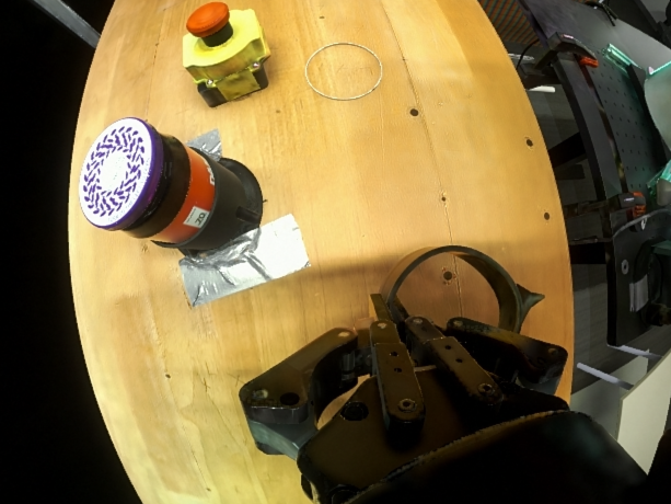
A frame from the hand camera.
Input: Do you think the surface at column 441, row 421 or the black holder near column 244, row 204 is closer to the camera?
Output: the surface at column 441, row 421
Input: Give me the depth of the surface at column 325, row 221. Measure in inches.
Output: 10.0 in
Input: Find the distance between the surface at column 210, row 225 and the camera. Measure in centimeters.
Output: 19.6 cm
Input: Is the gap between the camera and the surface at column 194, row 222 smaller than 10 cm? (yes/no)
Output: no
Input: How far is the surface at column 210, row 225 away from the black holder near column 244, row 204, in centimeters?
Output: 5.3 cm
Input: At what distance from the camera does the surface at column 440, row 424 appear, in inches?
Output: 2.7 in
